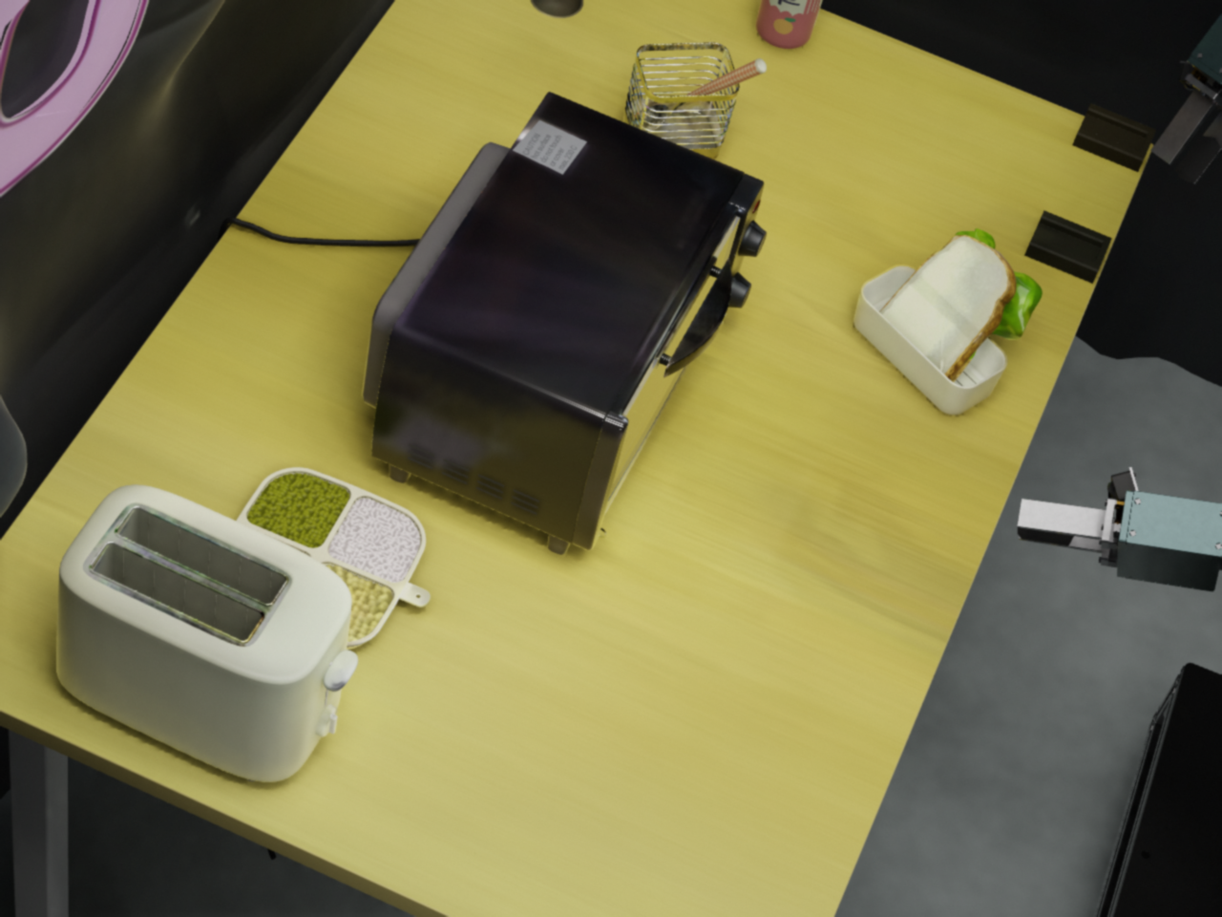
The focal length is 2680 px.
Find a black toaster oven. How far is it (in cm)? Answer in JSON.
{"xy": [607, 277], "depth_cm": 239.2}
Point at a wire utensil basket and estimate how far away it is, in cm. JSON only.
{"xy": [704, 138], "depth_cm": 280.3}
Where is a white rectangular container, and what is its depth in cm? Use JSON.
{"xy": [973, 379], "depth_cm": 265.9}
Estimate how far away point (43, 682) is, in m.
2.289
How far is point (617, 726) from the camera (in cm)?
235.2
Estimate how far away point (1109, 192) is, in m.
2.856
